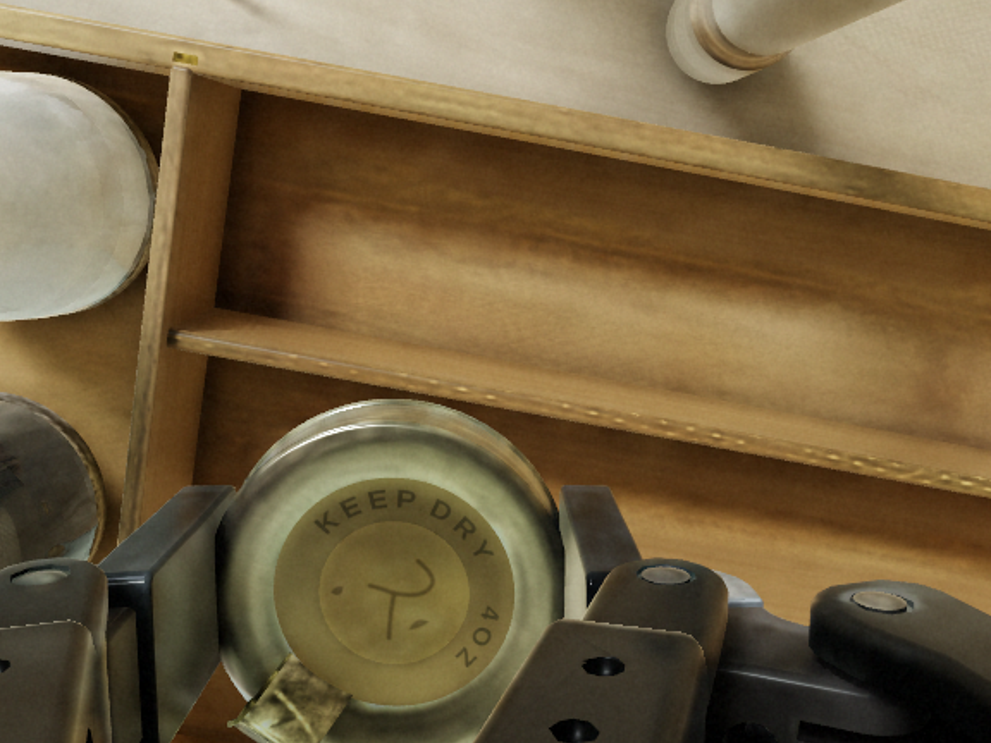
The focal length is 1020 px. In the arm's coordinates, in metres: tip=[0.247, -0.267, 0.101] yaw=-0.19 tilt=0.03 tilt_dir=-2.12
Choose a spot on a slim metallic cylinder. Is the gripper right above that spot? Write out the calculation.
Slim metallic cylinder: at (776, 2)
Going straight down, the gripper lands at: (446, 370)
Gap right in the image ≈ 0.064 m
Gap up in the image ≈ 0.082 m
Image right, in the arm's axes = (cos(yaw), sin(yaw)) = (cos(-0.19), sin(-0.19)) = (0.982, -0.189)
Image up, in the arm's axes = (-sin(yaw), cos(yaw)) = (0.189, 0.982)
Move = gap right · image right + gap up · image up = 0.064 · (0.982, -0.189) + 0.082 · (0.189, 0.982) = (0.078, 0.068) m
Target = tip + move = (0.247, -0.267) + (0.078, 0.068) = (0.325, -0.199) m
Distance to move = √(0.078² + 0.068²) = 0.103 m
Lined up (within 0.02 m)? 0.103 ≥ 0.02, so no
